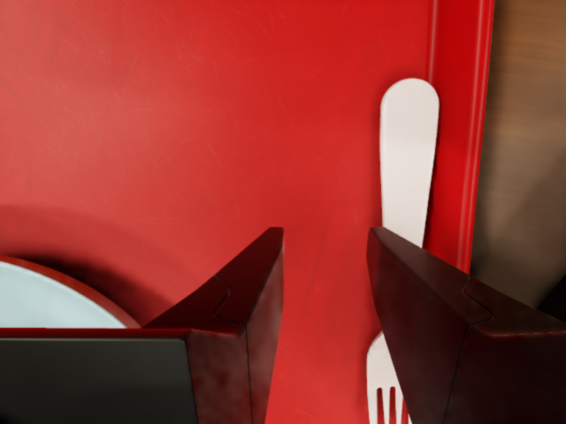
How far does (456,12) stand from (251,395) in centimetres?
14.1

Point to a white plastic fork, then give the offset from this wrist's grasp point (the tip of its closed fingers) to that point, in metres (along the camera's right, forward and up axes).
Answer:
[400,162], offset (0.034, 0.042, 0.028)

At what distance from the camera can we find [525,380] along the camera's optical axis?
46mm

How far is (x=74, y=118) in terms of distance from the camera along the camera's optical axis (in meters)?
0.156

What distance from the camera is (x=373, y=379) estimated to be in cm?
18.0

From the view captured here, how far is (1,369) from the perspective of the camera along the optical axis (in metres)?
0.037

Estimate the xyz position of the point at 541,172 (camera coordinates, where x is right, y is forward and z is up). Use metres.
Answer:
(0.108, 0.164, 0.016)

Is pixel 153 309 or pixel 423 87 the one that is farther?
pixel 153 309

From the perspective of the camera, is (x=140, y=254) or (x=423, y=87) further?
(x=140, y=254)

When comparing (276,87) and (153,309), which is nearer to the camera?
(276,87)

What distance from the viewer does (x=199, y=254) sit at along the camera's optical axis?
170 mm

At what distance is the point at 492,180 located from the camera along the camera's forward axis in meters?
0.165

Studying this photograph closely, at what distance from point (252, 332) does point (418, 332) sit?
0.033 meters

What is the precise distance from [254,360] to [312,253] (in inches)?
4.13

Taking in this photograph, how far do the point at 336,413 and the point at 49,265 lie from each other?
0.489 feet

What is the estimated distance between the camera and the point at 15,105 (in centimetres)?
15.5

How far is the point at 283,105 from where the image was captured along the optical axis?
0.154 metres

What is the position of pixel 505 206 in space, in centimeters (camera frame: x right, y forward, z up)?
(9.5, 16.7, 0.2)
